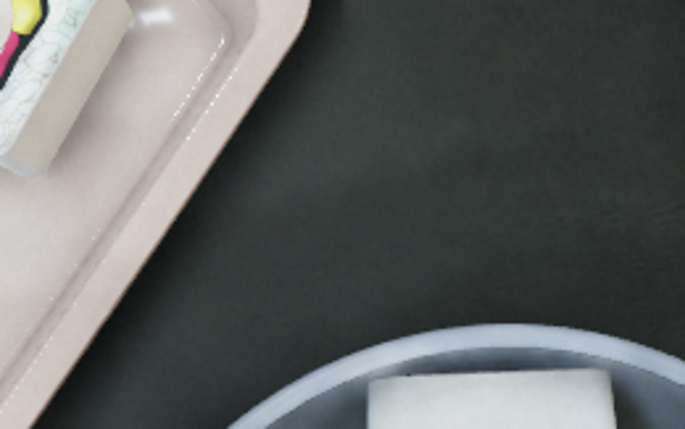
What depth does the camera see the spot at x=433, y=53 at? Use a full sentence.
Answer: The z-distance from the camera to the spot at x=433, y=53 is 0.237 meters.
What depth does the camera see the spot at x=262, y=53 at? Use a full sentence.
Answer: The z-distance from the camera to the spot at x=262, y=53 is 0.224 meters.
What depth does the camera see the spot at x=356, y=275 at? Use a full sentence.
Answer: The z-distance from the camera to the spot at x=356, y=275 is 0.231 meters.
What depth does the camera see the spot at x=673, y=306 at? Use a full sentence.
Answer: The z-distance from the camera to the spot at x=673, y=306 is 0.227 meters.
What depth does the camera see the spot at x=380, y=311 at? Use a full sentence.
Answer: The z-distance from the camera to the spot at x=380, y=311 is 0.229 meters.
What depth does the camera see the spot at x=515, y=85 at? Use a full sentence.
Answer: The z-distance from the camera to the spot at x=515, y=85 is 0.235 meters.
